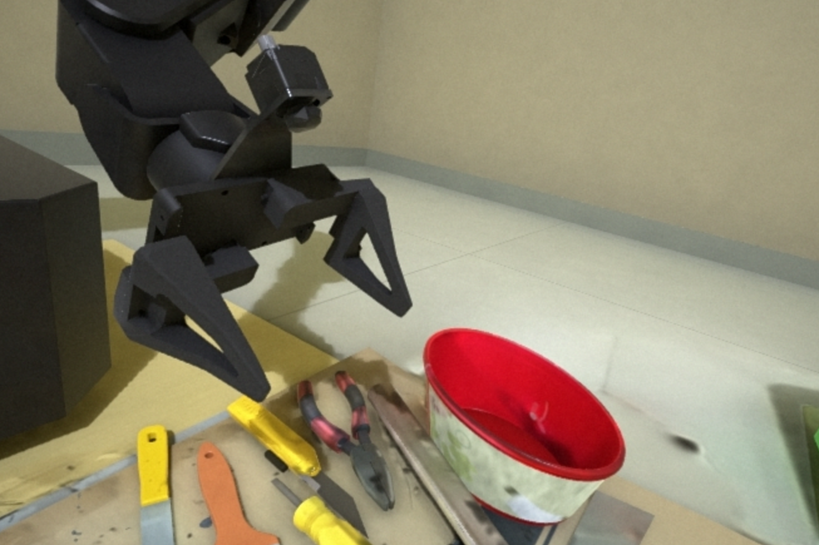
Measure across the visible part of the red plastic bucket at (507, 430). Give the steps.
Actual span ≈ 23.4 cm
Edge pixels: (430, 337), (585, 500)
Span in pixels = √((585 − 430)² + (500 − 337)²) = 225 px
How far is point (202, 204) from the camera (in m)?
0.23
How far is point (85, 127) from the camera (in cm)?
25.6
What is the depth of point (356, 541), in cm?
35.4
